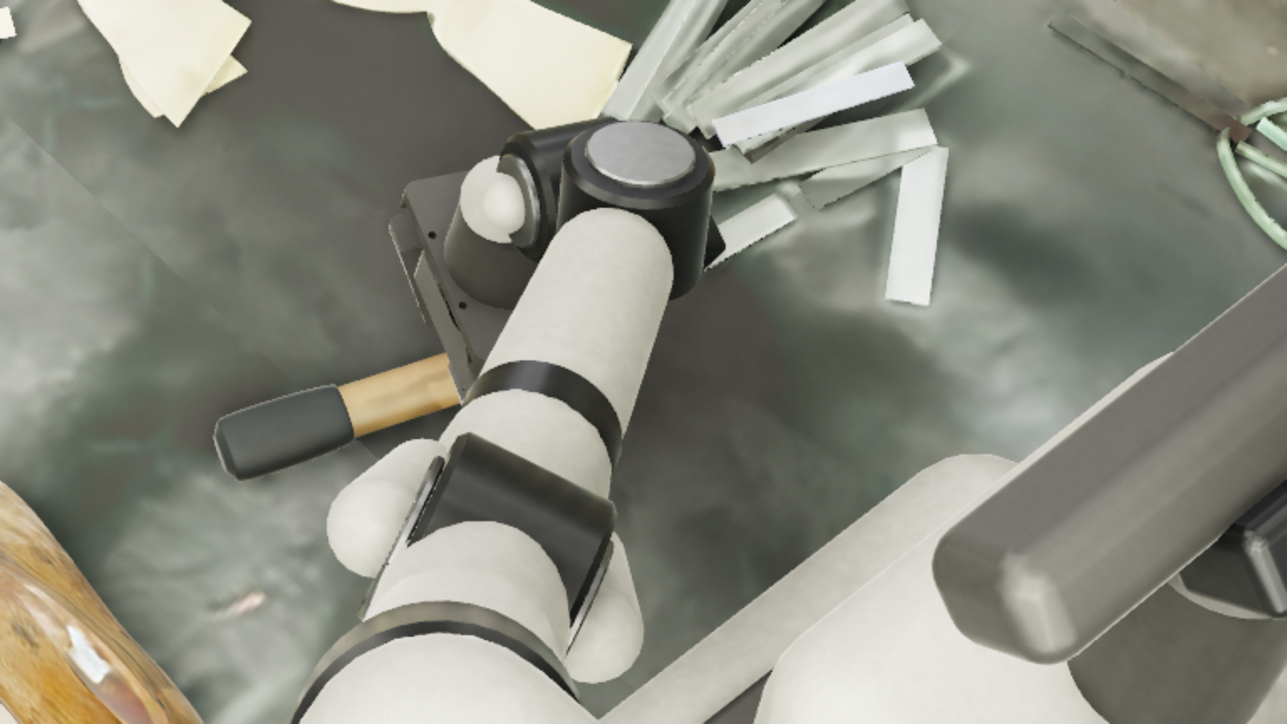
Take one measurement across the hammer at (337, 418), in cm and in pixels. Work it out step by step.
True size ≈ 3.1 cm
Endpoints: (326, 385), (346, 445)
Size in pixels = √((346 − 326)² + (445 − 385)²) = 63 px
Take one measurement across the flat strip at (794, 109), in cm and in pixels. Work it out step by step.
True size ≈ 10.9 cm
Endpoints: (717, 134), (908, 73)
Size in pixels = √((908 − 717)² + (134 − 73)²) = 201 px
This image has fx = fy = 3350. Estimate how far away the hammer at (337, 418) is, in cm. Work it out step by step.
Depth = focal length × true size / size in pixels = 3350 × 3.1 / 63 = 164.8 cm
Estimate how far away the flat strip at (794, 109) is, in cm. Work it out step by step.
Depth = focal length × true size / size in pixels = 3350 × 10.9 / 201 = 181.7 cm
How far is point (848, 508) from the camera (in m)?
1.644
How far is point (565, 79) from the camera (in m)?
1.747
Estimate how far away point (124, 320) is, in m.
1.660
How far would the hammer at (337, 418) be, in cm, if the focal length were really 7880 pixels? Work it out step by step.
Depth = focal length × true size / size in pixels = 7880 × 3.1 / 63 = 387.7 cm
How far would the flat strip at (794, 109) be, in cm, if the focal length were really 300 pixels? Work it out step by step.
Depth = focal length × true size / size in pixels = 300 × 10.9 / 201 = 16.3 cm
